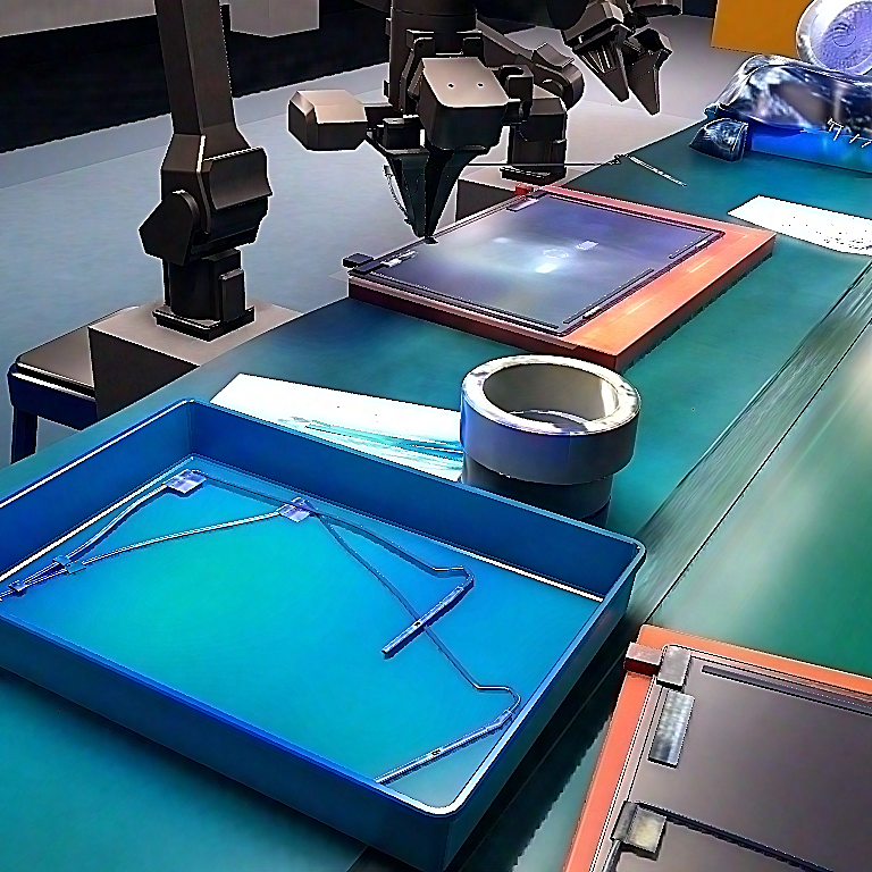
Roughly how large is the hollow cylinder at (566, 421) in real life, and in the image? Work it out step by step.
Physical span ≈ 10.7 cm
Opposite edges: (461, 411), (636, 428)
Span in pixels = √((636 - 461)² + (428 - 411)²) = 176 px
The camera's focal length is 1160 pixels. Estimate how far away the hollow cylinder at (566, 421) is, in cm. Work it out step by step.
Distance from the camera = focal length · physical span / span in pixels = 1160 · 10.7 / 176 = 70.5 cm
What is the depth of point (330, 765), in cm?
49.2
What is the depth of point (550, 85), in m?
1.385
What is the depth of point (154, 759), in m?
0.553
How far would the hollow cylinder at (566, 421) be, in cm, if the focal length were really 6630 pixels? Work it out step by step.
Distance from the camera = focal length · physical span / span in pixels = 6630 · 10.7 / 176 = 403.1 cm
